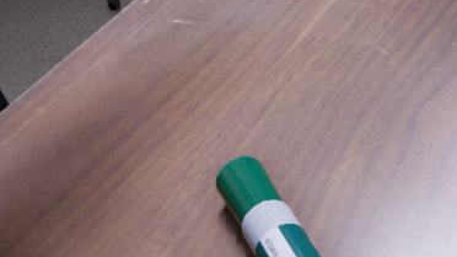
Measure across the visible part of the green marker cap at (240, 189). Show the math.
Real size: about 1.7 cm
Endpoints: (224, 200), (267, 173)
Size in pixels = sqrt((267 - 224)^2 + (200 - 173)^2) = 51 px
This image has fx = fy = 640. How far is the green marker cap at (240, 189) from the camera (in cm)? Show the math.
Depth = focal length * real size / size in pixels = 640 * 1.7 / 51 = 21.3 cm
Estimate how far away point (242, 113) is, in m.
0.27
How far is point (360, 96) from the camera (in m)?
0.26
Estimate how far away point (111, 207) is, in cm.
23.9
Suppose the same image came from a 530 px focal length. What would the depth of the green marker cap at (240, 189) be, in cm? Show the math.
Depth = focal length * real size / size in pixels = 530 * 1.7 / 51 = 17.7 cm
